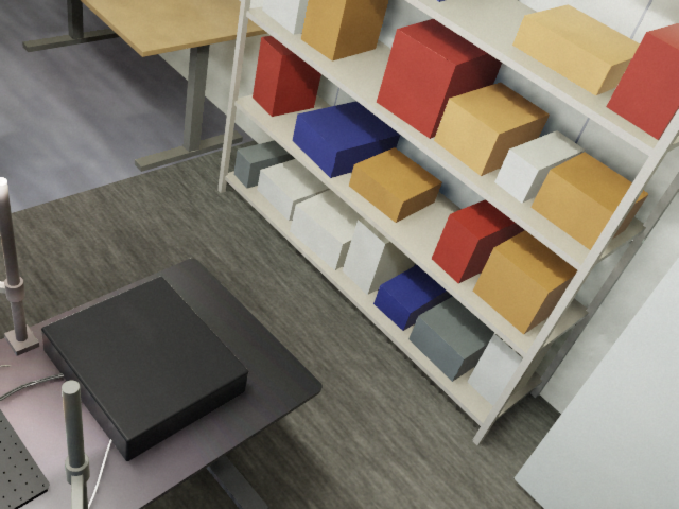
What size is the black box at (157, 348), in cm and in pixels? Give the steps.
Physical size: about 36.0 cm
Edge pixels: (83, 403), (200, 317)
Size in the image = sqrt((200 - 83)^2 + (403 - 317)^2) = 145 px
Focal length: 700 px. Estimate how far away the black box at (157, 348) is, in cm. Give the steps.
Distance from the camera = focal length * physical size / size in the image = 700 * 36.0 / 145 = 173.8 cm
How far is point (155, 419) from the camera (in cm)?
162.1
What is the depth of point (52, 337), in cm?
172.3
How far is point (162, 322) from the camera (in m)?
1.830
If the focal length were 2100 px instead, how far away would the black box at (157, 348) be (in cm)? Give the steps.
Distance from the camera = focal length * physical size / size in the image = 2100 * 36.0 / 145 = 521.4 cm
